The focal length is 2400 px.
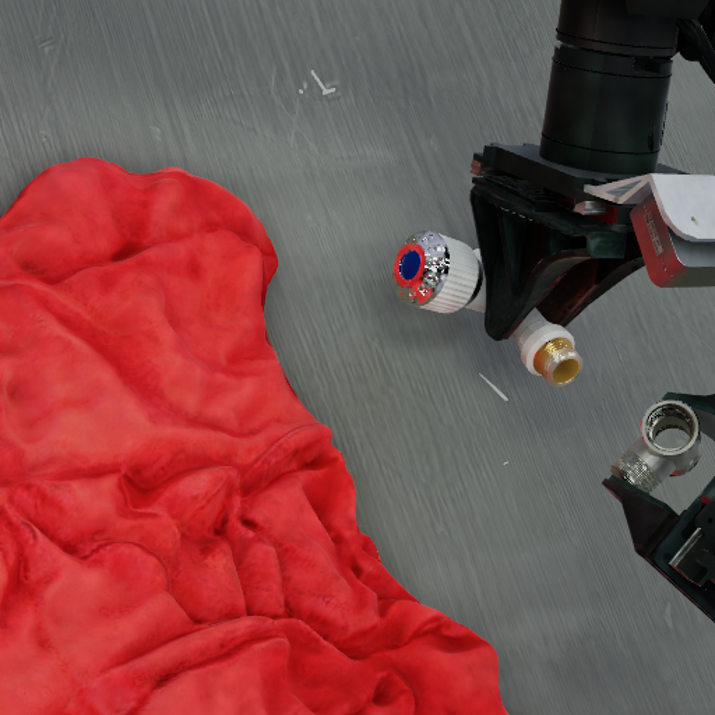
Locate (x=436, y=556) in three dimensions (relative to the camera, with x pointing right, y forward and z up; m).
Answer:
(0.039, 1.194, -0.099)

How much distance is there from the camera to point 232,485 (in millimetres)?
1096

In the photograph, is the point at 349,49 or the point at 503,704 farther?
the point at 349,49

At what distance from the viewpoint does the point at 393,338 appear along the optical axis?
4.087 feet

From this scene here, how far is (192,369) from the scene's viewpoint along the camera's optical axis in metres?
1.12

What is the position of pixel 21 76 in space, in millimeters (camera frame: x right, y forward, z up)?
(-169, 1204, 141)

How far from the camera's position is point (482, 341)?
1276 millimetres

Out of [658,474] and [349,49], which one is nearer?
[658,474]

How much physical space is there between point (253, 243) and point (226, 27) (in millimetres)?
143

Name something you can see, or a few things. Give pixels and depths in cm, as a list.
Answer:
- white water faucet [440, 273]: 118.4 cm
- metal pipe fitting [645, 464]: 104.5 cm

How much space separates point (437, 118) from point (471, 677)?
36.0cm

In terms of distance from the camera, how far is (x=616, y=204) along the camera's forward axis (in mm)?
1115

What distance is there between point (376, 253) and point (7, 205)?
8.21 inches

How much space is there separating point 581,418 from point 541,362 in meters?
0.11

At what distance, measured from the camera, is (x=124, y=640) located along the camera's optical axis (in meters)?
1.05

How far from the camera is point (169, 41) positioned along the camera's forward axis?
1.26m

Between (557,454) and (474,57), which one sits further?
(474,57)

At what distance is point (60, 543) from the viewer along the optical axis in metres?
1.07
